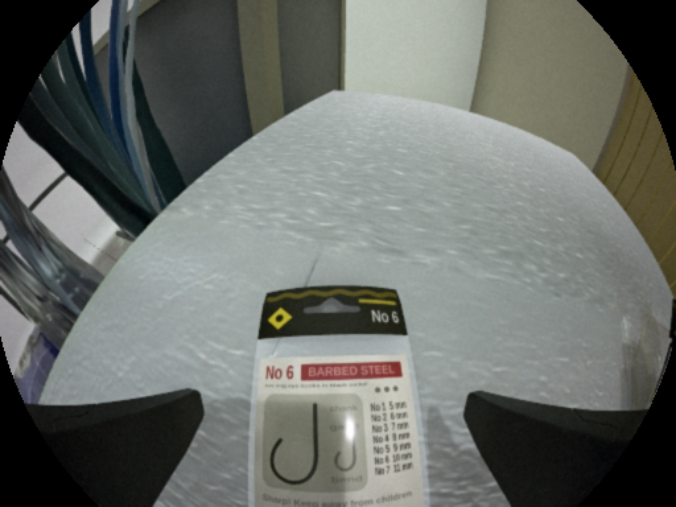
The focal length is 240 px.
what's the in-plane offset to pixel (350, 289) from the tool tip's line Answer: To line the gripper up with pixel (350, 289), it should move 0.3in to the right and 1.4in up.
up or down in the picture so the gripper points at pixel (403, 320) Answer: In the camera picture, the vertical way to aim at pixel (403, 320) is up.
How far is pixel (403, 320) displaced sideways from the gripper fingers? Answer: Lining my fingers up with pixel (403, 320) takes a sideways move of 1.3in to the right.
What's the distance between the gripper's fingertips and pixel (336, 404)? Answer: Pixel (336, 404) sits 0.7in from the gripper's fingertips.
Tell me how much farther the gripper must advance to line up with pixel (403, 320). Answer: In the pointing direction, the distance still to close between the jaws and pixel (403, 320) is 1.8in.
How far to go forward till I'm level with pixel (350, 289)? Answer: Moving straight along its axis, the tool tip reaches the level of pixel (350, 289) after 2.0in.
